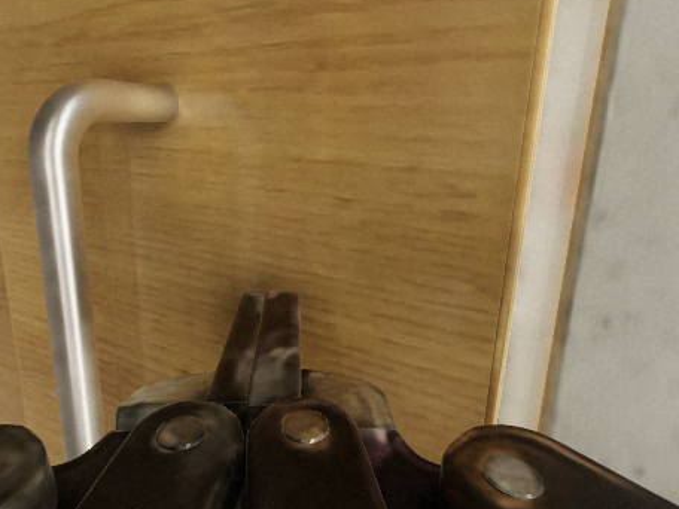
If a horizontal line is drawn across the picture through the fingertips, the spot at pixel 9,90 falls above it.
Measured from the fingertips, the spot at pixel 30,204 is 0.088 m away.
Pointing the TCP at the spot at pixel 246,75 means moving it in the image up.
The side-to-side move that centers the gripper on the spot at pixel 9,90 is 0.076 m to the left.
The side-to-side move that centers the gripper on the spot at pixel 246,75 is 0.005 m to the left.
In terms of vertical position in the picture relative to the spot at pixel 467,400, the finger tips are further up.
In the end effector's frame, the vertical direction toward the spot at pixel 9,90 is up.
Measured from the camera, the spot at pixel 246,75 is 0.086 m away.
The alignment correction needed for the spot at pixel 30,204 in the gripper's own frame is 0.074 m to the left and 0.019 m up.
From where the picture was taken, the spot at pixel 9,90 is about 0.122 m away.
